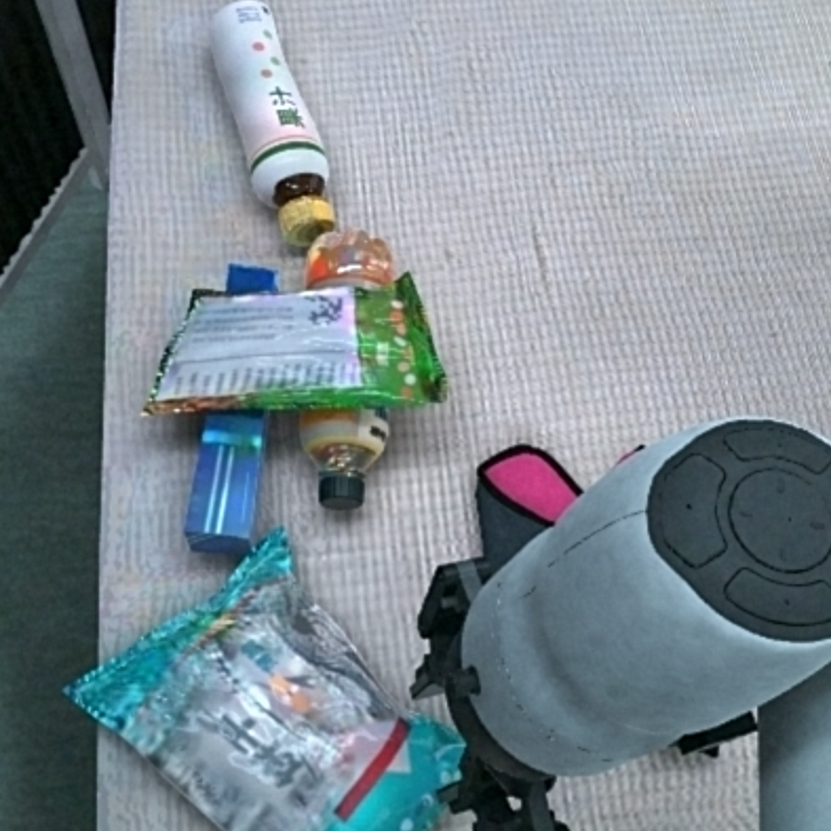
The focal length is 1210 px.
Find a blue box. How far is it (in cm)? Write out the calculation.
Position in the image: (209, 524)
Edges: (217, 552), (234, 409)
Size in the image = sqrt((234 - 217)^2 + (552 - 409)^2) = 144 px
Real size ≈ 9.6 cm
Depth = focal length * real size / size in the image = 1210 * 9.6 / 144 = 80.7 cm
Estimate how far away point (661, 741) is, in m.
0.43
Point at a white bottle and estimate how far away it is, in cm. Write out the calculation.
Position in the image: (287, 178)
Edges: (234, 113), (299, 92)
Size in the image = sqrt((299 - 234)^2 + (113 - 92)^2) = 68 px
Real size ≈ 5.5 cm
Depth = focal length * real size / size in the image = 1210 * 5.5 / 68 = 97.9 cm
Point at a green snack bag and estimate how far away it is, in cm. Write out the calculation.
Position in the image: (361, 323)
Edges: (162, 356), (432, 337)
Size in the image = sqrt((432 - 162)^2 + (356 - 337)^2) = 271 px
Real size ≈ 18.8 cm
Depth = focal length * real size / size in the image = 1210 * 18.8 / 271 = 83.9 cm
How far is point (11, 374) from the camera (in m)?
1.63
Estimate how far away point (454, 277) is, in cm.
95.1
